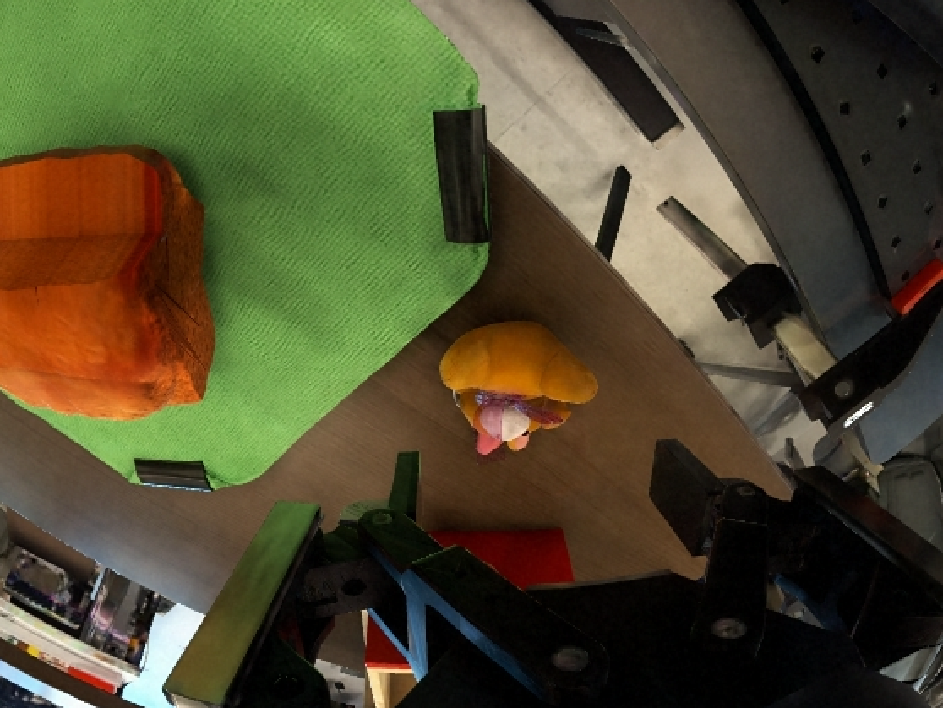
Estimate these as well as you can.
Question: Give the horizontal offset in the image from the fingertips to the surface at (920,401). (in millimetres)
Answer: right by 297 mm

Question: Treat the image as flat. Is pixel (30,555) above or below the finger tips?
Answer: below

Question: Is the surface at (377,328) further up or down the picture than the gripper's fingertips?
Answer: up

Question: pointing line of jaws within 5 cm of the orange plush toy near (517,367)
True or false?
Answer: true

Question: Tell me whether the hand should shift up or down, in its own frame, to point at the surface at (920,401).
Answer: down

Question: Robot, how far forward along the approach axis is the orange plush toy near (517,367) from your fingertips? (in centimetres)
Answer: approximately 3.3 cm

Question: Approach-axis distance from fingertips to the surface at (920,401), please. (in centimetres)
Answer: approximately 8.1 cm

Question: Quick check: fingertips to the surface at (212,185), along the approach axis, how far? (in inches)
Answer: approximately 1.1 in

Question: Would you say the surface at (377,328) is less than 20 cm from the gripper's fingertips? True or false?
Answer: true

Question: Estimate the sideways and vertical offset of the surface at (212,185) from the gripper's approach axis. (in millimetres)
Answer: left by 114 mm; up by 92 mm

